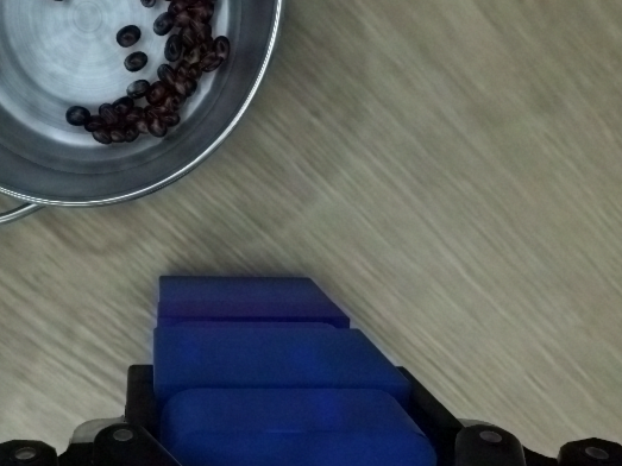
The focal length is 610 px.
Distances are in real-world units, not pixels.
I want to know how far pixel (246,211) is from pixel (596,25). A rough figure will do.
Approx. 15 centimeters
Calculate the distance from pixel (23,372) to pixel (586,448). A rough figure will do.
Approx. 20 centimeters
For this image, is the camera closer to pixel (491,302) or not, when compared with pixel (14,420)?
Nope
